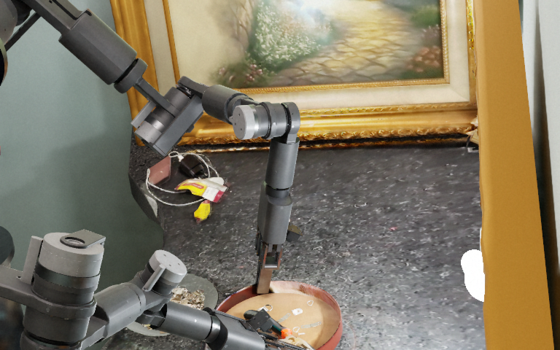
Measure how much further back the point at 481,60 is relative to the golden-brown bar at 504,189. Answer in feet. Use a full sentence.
Relative to the camera, the point at 481,60 is deeper than the golden-brown bar at 504,189 by 0.5 ft.
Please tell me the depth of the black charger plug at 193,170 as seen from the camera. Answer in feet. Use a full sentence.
The range from the camera to the black charger plug at 193,170 is 8.5 ft.
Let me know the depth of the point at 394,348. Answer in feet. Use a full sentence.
The image puts the point at 394,348 at a depth of 6.8 ft.
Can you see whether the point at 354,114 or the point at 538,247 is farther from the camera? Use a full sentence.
Looking at the point at 354,114 and the point at 538,247, the one further back is the point at 354,114.
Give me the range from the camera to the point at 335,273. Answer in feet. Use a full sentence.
Seen from the camera, the point at 335,273 lies at a depth of 7.5 ft.
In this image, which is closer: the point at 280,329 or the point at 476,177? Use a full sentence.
Of the point at 476,177 and the point at 280,329, the one nearer the lens is the point at 280,329.
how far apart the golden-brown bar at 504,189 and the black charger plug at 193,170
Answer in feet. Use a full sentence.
As the crow flies, the golden-brown bar at 504,189 to the black charger plug at 193,170 is 5.7 ft.
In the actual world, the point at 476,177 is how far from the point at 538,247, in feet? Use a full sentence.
Measured point to point, the point at 476,177 and the point at 538,247 are 5.6 ft apart.
